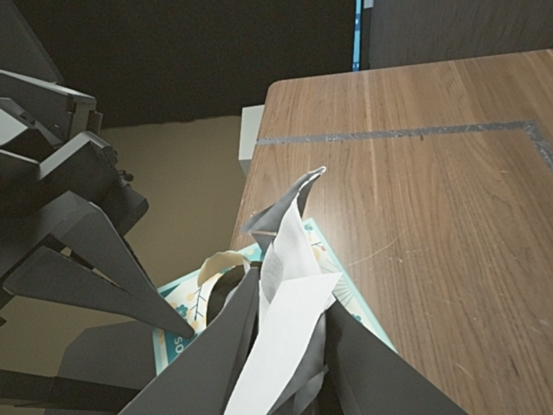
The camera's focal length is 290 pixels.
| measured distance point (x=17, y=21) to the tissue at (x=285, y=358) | 78.7 inches |
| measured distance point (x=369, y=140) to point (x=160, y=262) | 52.2 inches |
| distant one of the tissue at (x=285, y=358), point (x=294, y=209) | Point (x=294, y=209) |
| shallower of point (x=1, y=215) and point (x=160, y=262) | Point (x=1, y=215) |
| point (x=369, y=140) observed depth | 20.2 inches |
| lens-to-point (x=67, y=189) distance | 5.8 inches |
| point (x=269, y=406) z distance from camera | 1.2 inches |
